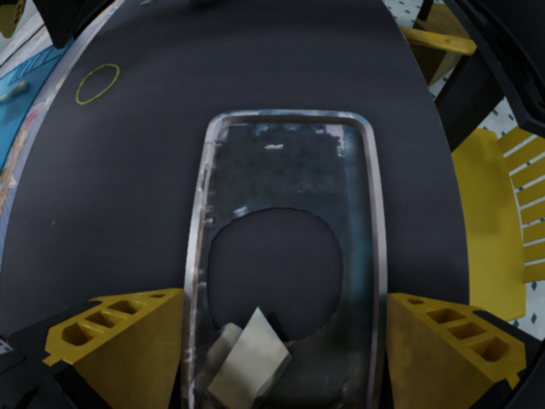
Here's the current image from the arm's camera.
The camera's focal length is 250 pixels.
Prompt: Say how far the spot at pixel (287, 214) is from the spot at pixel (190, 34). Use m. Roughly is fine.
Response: 0.16 m

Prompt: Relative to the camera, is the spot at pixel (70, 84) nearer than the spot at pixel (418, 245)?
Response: No

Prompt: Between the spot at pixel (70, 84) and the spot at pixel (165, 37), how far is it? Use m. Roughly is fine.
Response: 0.10 m

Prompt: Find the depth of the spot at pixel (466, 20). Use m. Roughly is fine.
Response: 0.16 m

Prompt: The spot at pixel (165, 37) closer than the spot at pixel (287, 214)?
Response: No

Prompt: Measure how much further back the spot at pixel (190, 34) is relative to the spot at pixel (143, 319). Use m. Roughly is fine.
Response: 0.10 m

